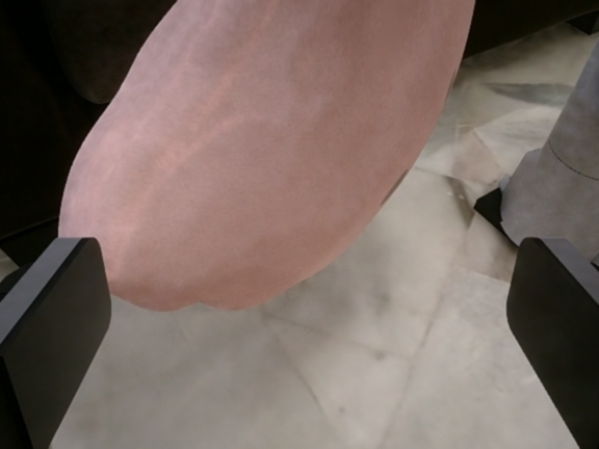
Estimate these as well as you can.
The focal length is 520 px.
### Check which of the spot at pixel column 71, row 418 and the spot at pixel column 238, row 275 is farther from the camera.
It would be the spot at pixel column 71, row 418.

### Not the pixel distance, the real one: how far is the spot at pixel column 105, row 179 from the spot at pixel column 217, row 286?
8.4 centimetres

### Any idea how far the spot at pixel column 238, row 275 is from the spot at pixel column 457, row 219?
The distance is about 54.1 centimetres.

### Between the spot at pixel column 105, row 179 and the spot at pixel column 561, row 354, which is nearer the lens?
The closer one is the spot at pixel column 561, row 354.

